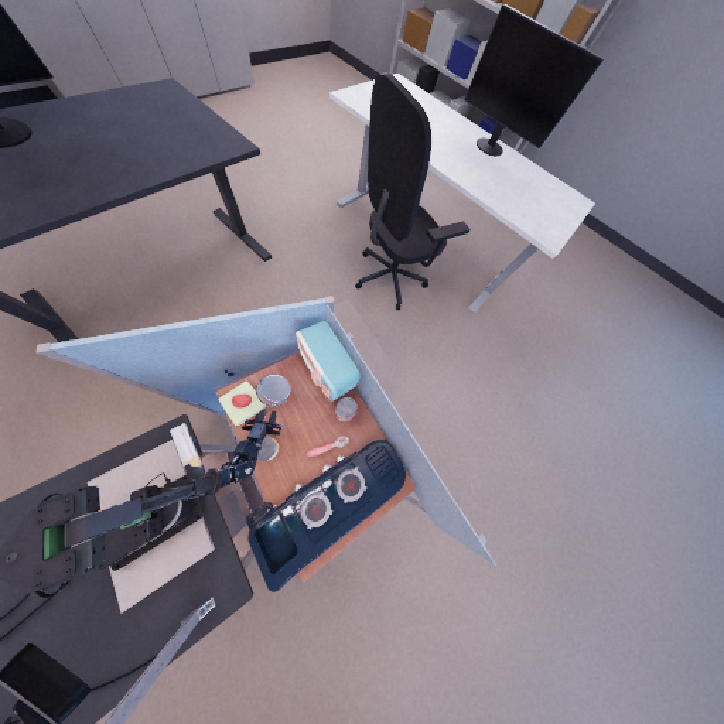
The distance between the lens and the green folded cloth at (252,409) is 0.71 m.
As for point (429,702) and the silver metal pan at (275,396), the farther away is point (429,702).
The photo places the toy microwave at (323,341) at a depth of 0.68 m.
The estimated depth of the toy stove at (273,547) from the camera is 0.59 m.
